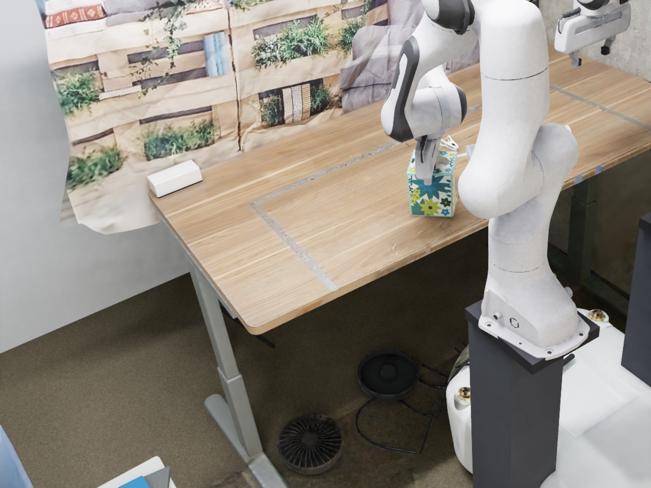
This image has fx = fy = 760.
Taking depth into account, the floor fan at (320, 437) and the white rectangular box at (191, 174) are 3.0 ft apart.
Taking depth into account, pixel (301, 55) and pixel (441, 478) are 4.3 ft apart.
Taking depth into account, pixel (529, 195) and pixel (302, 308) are 1.9 ft apart.
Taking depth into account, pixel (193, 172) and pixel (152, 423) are 3.2 ft apart.
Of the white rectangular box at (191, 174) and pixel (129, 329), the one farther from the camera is pixel (129, 329).
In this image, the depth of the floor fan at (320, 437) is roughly 7.8 ft.
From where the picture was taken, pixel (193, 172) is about 7.1 ft away.
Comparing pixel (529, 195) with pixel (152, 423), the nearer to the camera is pixel (529, 195).
